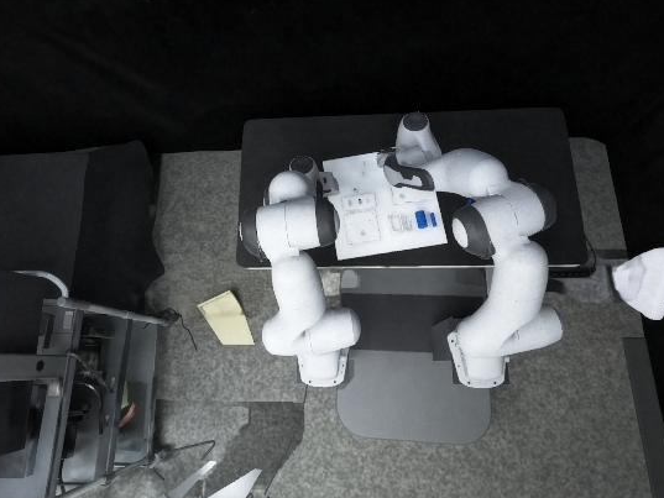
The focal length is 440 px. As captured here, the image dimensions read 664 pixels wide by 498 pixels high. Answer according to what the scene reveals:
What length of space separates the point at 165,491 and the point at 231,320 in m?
0.849

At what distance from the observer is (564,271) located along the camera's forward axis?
7.314 feet

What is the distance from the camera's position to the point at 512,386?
7.035 feet

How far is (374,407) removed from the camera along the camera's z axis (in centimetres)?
188.3

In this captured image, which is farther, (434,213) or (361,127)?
(361,127)

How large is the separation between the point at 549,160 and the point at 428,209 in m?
0.476

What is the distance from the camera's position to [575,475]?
6.679 ft

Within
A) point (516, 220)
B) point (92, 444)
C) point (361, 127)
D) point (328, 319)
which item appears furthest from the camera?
point (92, 444)

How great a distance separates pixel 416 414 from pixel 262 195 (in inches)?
43.50

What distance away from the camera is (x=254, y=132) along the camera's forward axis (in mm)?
1688

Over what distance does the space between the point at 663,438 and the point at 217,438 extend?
2.055 metres

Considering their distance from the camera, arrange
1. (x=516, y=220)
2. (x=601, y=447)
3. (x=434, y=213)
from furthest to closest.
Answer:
1. (x=601, y=447)
2. (x=434, y=213)
3. (x=516, y=220)

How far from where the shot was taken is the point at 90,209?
1751 mm

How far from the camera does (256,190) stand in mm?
1625

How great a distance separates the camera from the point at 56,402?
4.905 ft

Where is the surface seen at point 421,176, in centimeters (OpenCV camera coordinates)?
(22.3, -18.4, 109.8)

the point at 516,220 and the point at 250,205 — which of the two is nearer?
the point at 516,220

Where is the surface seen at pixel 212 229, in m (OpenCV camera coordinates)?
(-0.677, -0.114, 2.448)

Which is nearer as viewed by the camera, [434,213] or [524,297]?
[524,297]

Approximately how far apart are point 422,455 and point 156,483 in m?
1.280

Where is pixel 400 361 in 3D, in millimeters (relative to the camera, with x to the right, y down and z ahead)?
(293, 484, 1921)

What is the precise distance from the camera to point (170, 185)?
2534 millimetres

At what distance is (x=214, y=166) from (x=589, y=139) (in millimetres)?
2122
